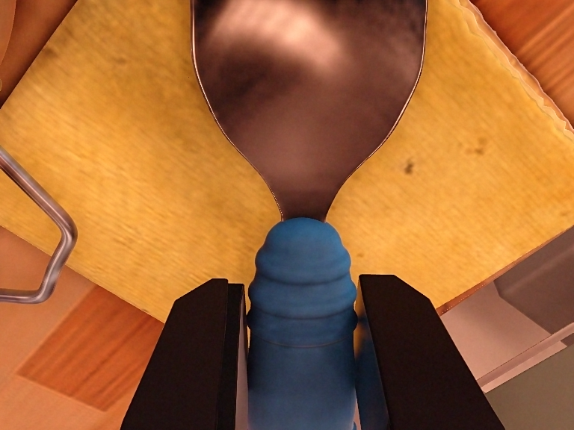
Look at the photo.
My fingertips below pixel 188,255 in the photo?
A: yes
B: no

A

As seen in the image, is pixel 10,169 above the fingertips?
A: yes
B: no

A

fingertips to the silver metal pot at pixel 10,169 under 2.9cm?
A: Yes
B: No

B

